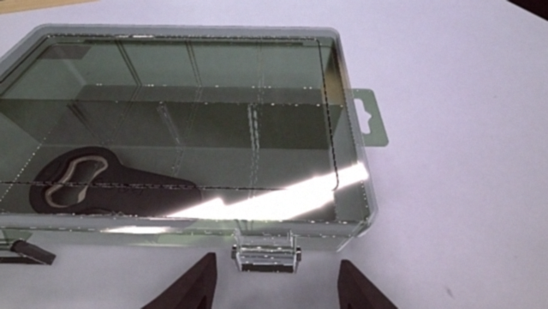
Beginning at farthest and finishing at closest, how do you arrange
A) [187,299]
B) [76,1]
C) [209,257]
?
[76,1] → [209,257] → [187,299]

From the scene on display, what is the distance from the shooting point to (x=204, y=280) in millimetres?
85

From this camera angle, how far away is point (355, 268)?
9.1cm

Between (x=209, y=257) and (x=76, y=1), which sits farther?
(x=76, y=1)

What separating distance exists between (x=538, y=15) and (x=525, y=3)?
3.35 inches

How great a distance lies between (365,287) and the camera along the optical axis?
78 mm

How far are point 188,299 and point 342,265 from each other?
0.057m

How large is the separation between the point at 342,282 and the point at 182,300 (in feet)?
0.192

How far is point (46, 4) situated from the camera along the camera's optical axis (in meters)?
0.334

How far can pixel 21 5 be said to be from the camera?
0.332 m

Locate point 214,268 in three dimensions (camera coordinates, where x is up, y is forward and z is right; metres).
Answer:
(-0.044, 0.099, -0.023)

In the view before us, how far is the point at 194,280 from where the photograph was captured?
78mm

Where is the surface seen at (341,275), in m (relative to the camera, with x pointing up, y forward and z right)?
(-0.046, 0.098, 0.026)

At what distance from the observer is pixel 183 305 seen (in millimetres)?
69

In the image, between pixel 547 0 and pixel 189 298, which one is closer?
pixel 189 298

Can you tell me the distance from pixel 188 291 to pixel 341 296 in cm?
5.8

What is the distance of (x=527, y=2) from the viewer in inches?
33.24
